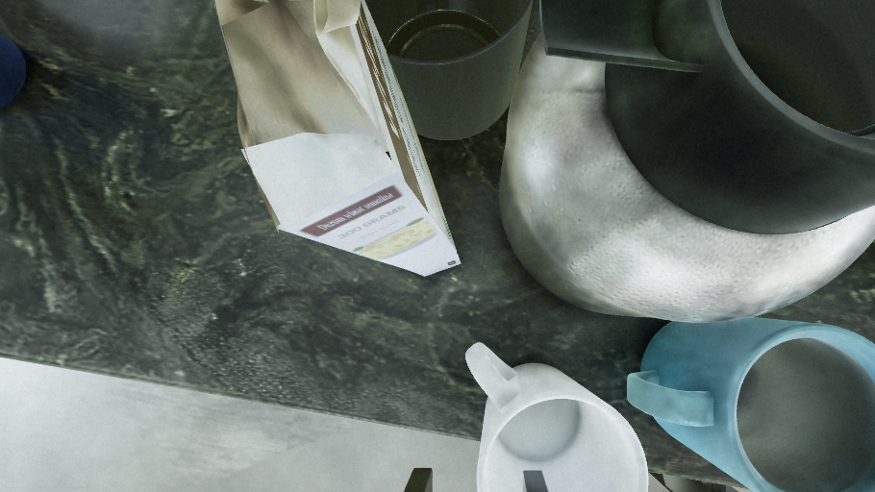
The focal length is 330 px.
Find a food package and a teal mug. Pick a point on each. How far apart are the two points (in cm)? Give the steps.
Food package: pixel (335, 117), depth ~ 13.7 cm
Teal mug: pixel (773, 415), depth ~ 19.7 cm
Gap in the image plane ~ 27.7 cm
Depth gap = 19.7 - 13.7 = 6.0 cm
Total distance = sqrt(gap in the image plane**2 + depth gap**2) = sqrt(27.7**2 + 6.0**2) = 28.3 cm
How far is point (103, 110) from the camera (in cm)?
24.3
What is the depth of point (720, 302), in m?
0.122
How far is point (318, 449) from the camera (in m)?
1.049
